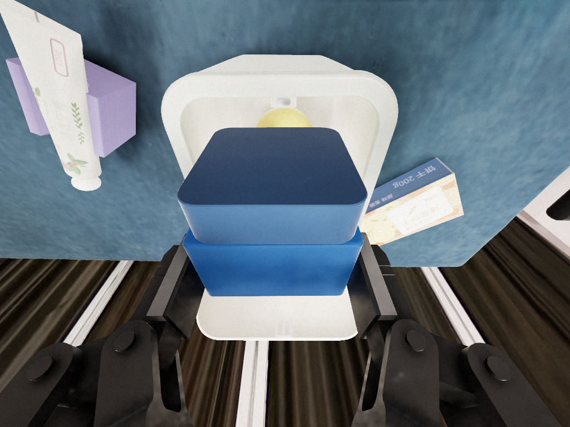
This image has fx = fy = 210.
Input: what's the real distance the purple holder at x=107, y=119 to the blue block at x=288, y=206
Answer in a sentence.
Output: In the real scene, the purple holder at x=107, y=119 and the blue block at x=288, y=206 are separated by 27.9 centimetres, point to point.
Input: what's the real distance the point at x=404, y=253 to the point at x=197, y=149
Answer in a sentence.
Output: In the real scene, the point at x=404, y=253 and the point at x=197, y=149 are separated by 49.4 centimetres, point to point.
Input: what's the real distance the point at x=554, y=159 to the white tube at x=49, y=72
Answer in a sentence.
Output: In the real scene, the point at x=554, y=159 and the white tube at x=49, y=72 are separated by 64.4 centimetres, point to point.
